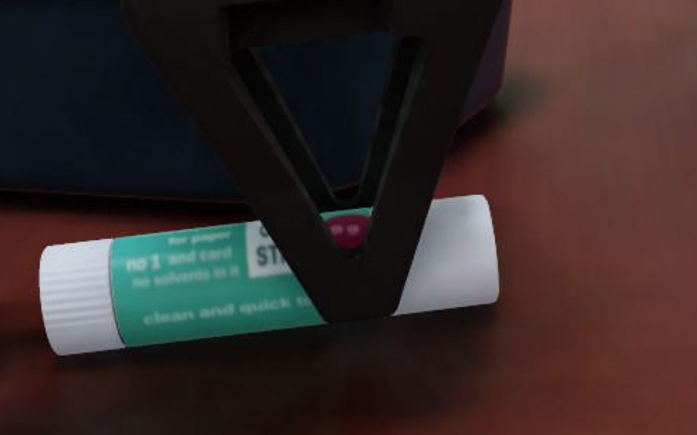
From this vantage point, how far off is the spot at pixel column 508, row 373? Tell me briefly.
272 millimetres from the camera.
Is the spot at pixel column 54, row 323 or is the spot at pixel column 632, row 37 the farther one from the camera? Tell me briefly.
The spot at pixel column 632, row 37 is deeper.
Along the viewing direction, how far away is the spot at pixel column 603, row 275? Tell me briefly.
Approximately 312 millimetres.
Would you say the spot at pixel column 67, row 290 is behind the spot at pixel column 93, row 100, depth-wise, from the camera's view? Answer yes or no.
No.
